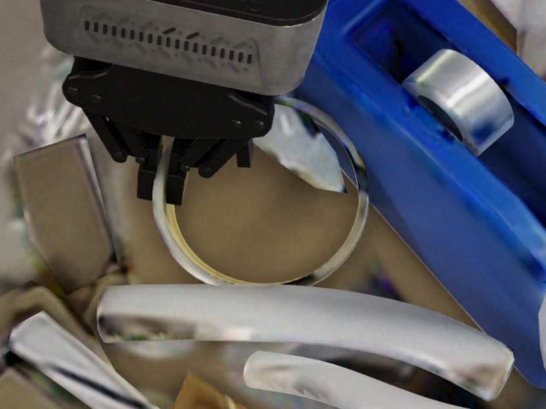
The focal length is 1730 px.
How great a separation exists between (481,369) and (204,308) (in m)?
0.122

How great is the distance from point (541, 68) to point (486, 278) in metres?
0.110

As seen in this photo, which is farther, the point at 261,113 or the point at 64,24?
the point at 261,113

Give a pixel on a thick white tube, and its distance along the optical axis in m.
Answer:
(462, 357), 0.731 m

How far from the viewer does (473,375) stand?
2.391ft

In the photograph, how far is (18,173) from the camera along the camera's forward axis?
2.625 feet

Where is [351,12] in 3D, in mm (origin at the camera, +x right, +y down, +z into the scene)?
(35, -85, 764)

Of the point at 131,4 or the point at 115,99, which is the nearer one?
the point at 131,4

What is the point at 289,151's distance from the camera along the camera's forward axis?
77.8 centimetres

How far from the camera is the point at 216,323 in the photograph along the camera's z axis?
2.460 ft

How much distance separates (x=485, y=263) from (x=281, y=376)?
10.1 centimetres

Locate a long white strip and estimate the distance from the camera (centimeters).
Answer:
(45,355), 76.9 centimeters

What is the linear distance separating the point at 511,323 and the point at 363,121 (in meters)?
0.110

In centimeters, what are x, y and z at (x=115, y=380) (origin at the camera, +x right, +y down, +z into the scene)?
(-7.0, 7.8, 76.5)

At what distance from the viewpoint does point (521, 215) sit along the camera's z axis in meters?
0.709

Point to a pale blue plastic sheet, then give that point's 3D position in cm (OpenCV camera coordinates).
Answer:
[290,146], at (0.8, -2.6, 77.9)

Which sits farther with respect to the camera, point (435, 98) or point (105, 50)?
point (435, 98)

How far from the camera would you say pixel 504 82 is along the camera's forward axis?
2.396ft

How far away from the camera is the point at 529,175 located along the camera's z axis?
773mm

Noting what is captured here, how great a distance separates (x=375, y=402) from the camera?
72.5cm
